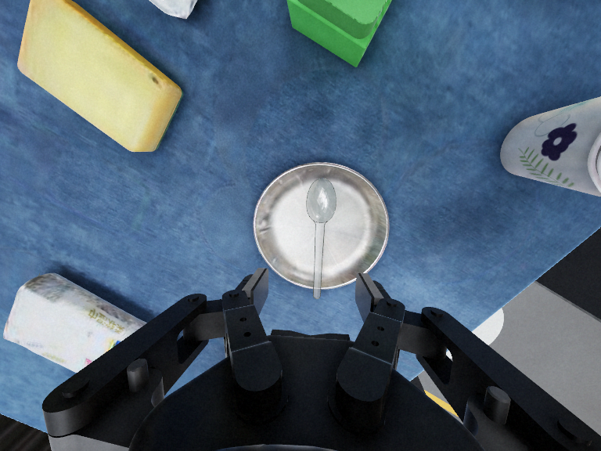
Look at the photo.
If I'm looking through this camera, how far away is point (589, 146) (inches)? 4.7 inches
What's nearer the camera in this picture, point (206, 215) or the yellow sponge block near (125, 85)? the yellow sponge block near (125, 85)
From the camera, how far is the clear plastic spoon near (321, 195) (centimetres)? 21.4 centimetres
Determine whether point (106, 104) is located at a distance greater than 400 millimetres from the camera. no
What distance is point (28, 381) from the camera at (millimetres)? 365 millimetres
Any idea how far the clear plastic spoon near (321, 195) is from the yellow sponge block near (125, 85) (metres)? 0.187 metres
